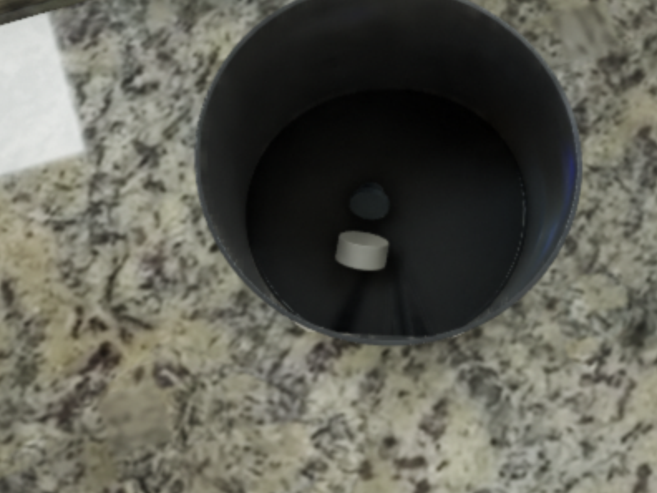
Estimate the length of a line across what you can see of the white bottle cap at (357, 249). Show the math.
Actual size ≈ 2.3 cm
Opposite edges: (336, 246), (386, 254)
Size in pixels = √((386 − 336)² + (254 − 246)²) = 51 px
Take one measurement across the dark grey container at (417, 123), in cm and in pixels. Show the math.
Actual size ≈ 14.3 cm
Opposite edges: (194, 163), (581, 163)
Size in pixels = 581 − 194 = 387 px
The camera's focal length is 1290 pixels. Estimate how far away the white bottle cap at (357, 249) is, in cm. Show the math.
Distance from the camera = focal length × actual size / size in pixels = 1290 × 2.3 / 51 = 58.2 cm
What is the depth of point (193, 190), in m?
0.616
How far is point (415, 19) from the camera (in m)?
0.505
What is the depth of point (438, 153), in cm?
61.8
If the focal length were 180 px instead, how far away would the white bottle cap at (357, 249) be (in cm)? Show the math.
Distance from the camera = focal length × actual size / size in pixels = 180 × 2.3 / 51 = 8.1 cm
